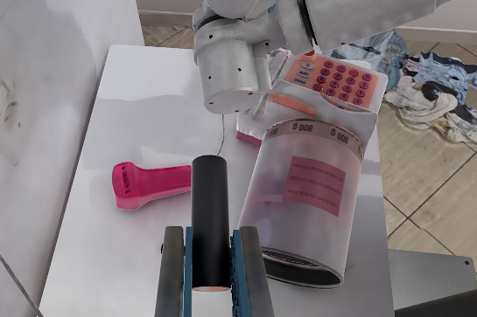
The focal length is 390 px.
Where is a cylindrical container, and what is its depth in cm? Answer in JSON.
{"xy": [295, 235], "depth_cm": 39.0}
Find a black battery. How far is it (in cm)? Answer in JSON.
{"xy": [216, 242], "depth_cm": 13.4}
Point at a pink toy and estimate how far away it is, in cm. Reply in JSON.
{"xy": [138, 183], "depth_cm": 51.6}
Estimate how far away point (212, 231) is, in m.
0.135
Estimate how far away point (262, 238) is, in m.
0.400
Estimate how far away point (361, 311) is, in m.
0.477
